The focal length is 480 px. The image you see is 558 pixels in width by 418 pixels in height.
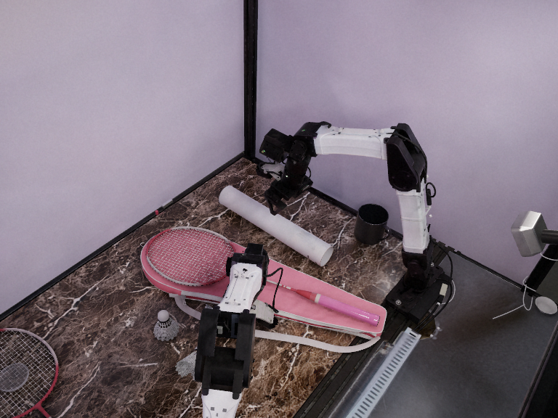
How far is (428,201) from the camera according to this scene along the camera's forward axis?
44.60 inches

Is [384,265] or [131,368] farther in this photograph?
[384,265]

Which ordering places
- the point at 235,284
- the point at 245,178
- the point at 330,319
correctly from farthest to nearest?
the point at 245,178, the point at 330,319, the point at 235,284

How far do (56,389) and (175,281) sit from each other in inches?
14.18

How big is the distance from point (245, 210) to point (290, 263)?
21.9 centimetres

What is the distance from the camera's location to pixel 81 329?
1174 mm

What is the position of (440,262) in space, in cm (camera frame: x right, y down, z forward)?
(47.0, 15.5, 138.5)

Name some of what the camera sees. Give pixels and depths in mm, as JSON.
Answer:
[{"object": "dark cup", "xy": [368, 215], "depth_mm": 1455}, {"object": "badminton racket", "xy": [38, 406], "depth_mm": 1020}, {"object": "white shuttlecock tube", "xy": [281, 228], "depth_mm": 1375}]

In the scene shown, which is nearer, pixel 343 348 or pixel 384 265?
pixel 343 348

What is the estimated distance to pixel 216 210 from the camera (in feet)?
4.928

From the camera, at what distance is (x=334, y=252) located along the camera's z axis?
1.395 m

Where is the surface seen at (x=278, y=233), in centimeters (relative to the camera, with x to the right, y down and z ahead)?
(-0.1, 7.1, 137.9)

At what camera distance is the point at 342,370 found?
3.692ft

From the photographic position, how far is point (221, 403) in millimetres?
778

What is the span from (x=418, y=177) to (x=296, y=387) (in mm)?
549

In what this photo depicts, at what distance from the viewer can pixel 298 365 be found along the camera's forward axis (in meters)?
1.130

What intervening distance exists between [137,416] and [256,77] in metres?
1.059

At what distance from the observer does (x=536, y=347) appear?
3.899ft
